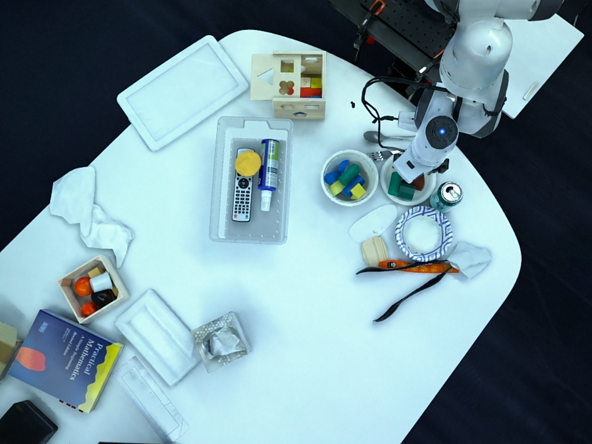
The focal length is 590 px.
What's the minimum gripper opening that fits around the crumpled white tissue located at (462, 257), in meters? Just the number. 0.09
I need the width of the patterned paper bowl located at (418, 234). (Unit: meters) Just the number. 0.15
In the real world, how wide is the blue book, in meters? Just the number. 0.25
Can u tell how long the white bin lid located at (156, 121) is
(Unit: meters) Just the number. 0.34
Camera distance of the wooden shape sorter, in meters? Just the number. 1.53
